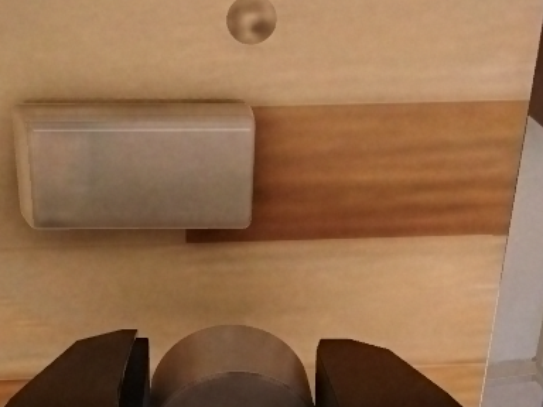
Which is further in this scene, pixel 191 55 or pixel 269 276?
pixel 269 276

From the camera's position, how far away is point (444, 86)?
163 mm

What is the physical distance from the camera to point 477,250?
179 mm

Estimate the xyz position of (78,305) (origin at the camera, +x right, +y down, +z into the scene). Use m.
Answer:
(-0.040, 0.021, 0.174)

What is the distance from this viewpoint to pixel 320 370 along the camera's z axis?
0.13m

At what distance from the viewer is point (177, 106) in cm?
15.5

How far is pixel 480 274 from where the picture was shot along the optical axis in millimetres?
182

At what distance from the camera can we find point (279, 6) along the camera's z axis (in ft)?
0.50

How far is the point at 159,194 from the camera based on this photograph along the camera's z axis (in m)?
0.15

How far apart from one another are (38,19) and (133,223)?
40 millimetres

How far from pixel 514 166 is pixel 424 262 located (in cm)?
2.6

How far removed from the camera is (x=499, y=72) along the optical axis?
0.16 meters

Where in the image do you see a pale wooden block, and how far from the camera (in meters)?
[143, 170], 0.152 meters

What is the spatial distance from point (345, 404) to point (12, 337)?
0.09m

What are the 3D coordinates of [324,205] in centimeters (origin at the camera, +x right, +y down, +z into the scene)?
(1.0, 0.0, 17.1)

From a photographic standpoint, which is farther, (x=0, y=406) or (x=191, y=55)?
(x=0, y=406)

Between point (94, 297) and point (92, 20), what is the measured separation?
57mm
